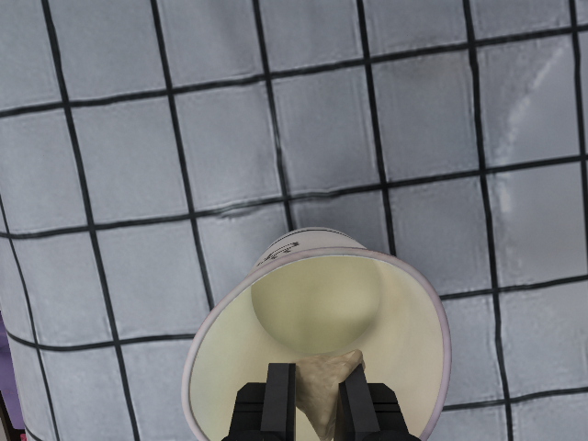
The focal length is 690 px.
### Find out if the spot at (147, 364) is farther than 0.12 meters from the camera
Yes.

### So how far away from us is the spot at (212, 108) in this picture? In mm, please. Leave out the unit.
263

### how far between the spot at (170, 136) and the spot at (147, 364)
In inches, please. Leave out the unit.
3.7

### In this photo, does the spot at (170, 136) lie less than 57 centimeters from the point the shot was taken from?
Yes.

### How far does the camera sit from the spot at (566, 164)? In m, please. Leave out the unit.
0.266

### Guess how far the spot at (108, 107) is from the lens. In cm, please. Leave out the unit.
26.2

